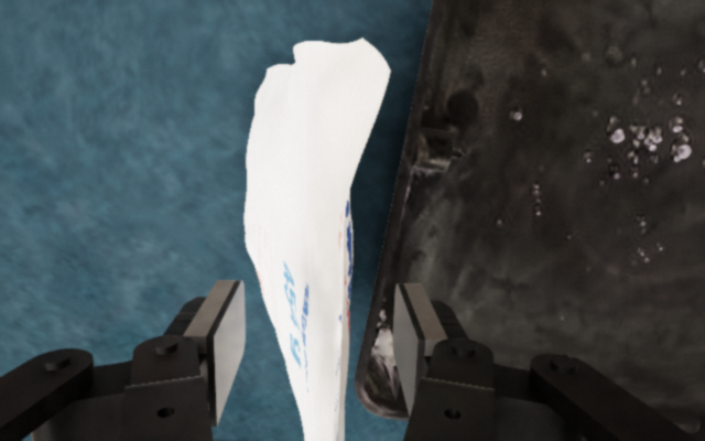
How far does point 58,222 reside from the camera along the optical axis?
28.7 cm

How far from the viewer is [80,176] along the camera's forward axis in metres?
0.282

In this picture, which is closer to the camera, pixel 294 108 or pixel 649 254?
pixel 294 108

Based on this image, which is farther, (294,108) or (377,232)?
(377,232)

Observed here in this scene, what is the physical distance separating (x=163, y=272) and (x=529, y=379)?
0.233m

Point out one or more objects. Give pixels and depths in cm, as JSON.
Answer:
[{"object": "white sugar bag", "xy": [291, 152], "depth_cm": 17.7}]

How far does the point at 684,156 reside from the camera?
27.7 cm

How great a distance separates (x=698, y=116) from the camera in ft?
0.912

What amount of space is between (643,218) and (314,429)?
0.217m

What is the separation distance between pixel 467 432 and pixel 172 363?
5.7 centimetres

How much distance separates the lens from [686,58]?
0.271 m

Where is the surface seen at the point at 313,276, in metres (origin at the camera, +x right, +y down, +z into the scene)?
(-0.011, 0.015, 0.146)

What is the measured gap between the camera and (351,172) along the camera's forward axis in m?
0.110

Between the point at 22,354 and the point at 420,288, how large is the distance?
264 millimetres

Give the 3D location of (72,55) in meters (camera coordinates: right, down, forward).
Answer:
(-0.138, -0.081, 0.267)

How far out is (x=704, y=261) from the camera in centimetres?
29.7

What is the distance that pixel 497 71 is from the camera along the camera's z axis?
0.269 meters

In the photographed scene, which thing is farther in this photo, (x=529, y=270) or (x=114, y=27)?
(x=529, y=270)
